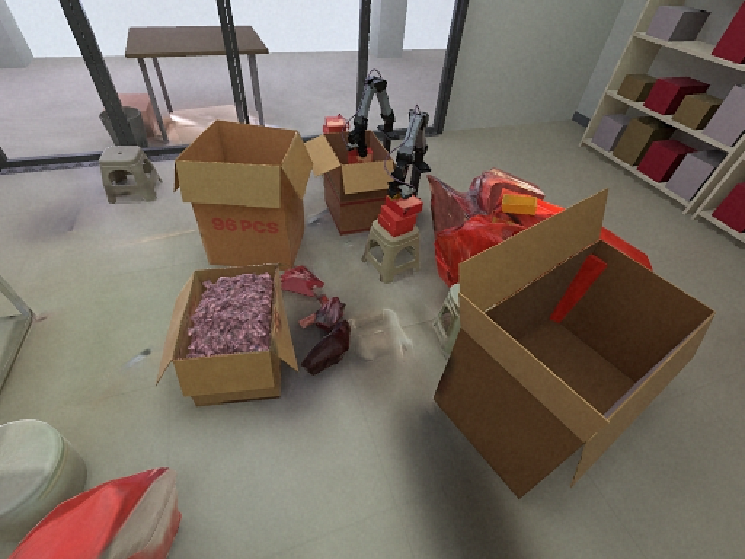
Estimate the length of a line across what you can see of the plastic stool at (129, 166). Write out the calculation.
Actual size ≈ 34.2 cm
Edge pixels: (129, 145), (131, 194)
Apparent size = sqrt((131 - 129)^2 + (194 - 145)^2) = 49 px
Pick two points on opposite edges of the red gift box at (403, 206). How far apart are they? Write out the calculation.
Actual size ≈ 19.1 cm
Edge pixels: (388, 207), (423, 205)
Apparent size = sqrt((423 - 388)^2 + (207 - 205)^2) = 35 px
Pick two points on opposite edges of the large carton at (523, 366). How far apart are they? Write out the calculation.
Actual size ≈ 108.6 cm
Edge pixels: (456, 426), (641, 265)
Apparent size = sqrt((641 - 456)^2 + (426 - 265)^2) = 245 px
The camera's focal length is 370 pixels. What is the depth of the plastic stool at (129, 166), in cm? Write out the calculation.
Depth = focal length * actual size / apparent size = 370 * 34.2 / 49 = 258.2 cm
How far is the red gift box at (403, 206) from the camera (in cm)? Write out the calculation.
Depth = focal length * actual size / apparent size = 370 * 19.1 / 35 = 201.9 cm
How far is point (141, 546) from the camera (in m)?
1.07
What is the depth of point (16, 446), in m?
1.24
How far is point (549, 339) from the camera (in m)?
2.02
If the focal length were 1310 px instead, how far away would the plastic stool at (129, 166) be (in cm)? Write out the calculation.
Depth = focal length * actual size / apparent size = 1310 * 34.2 / 49 = 914.3 cm
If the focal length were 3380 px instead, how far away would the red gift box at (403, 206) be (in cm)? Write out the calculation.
Depth = focal length * actual size / apparent size = 3380 * 19.1 / 35 = 1844.5 cm
